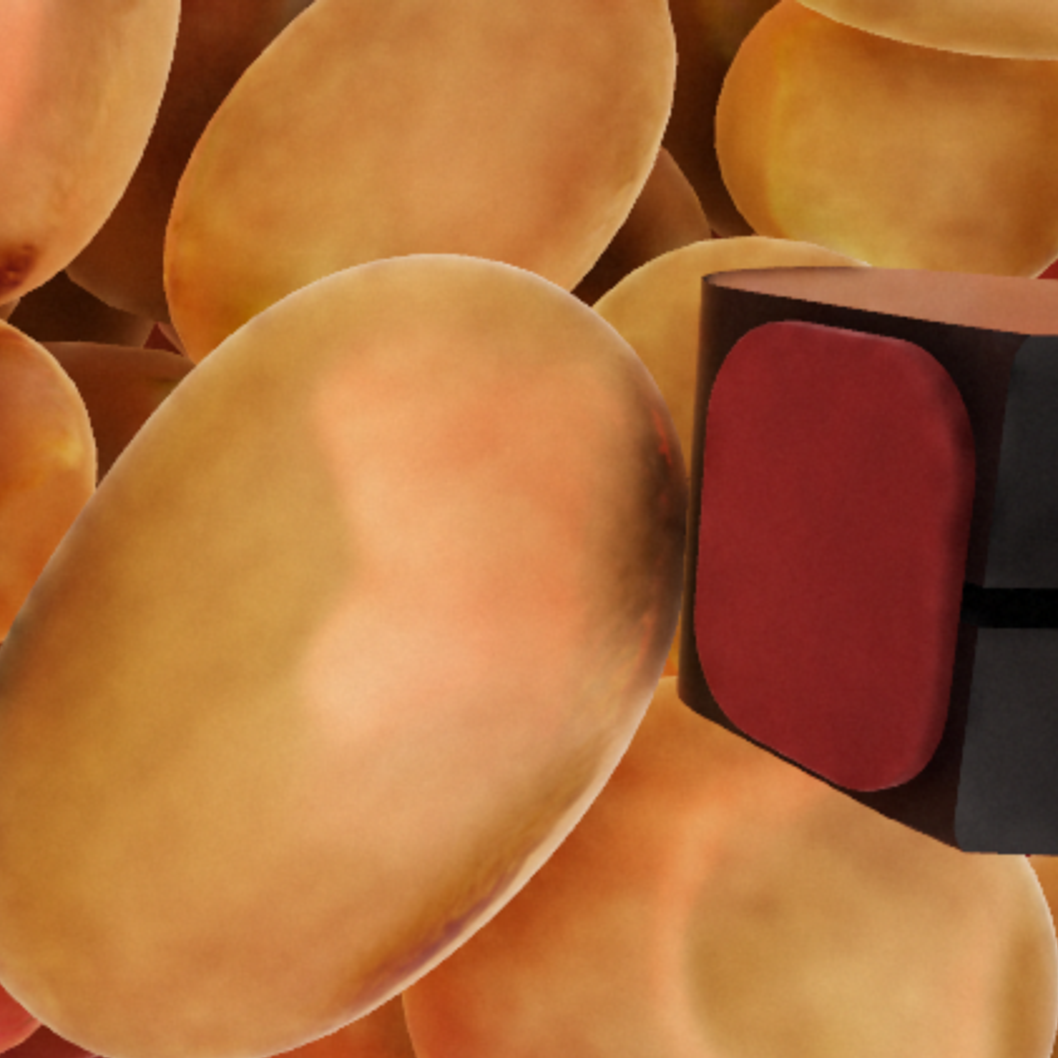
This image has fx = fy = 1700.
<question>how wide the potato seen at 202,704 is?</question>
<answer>0.053 meters</answer>
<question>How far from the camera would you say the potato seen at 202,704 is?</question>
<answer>0.145 meters</answer>
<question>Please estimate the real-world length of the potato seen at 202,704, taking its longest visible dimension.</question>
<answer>0.083 meters</answer>
